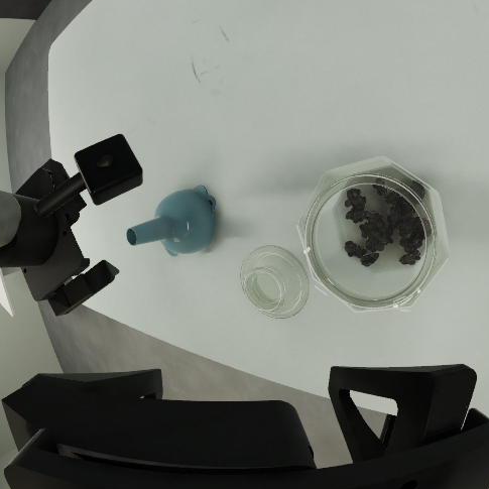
Give the horizontal offset in the image from the fingertips to the surface at <468, 285>. Use m. Answer: Best guess: 0.246 meters to the right.
Is the blue funnel at <195, 230> at a distance of less than 0.5 meters from the tips of the gripper fingers? Yes or no? Answer: yes
What's the vertical misalignment between the gripper heading and the surface at <468, 285>, seen in the wrist cam? Use m. Answer: 0.030 meters up.
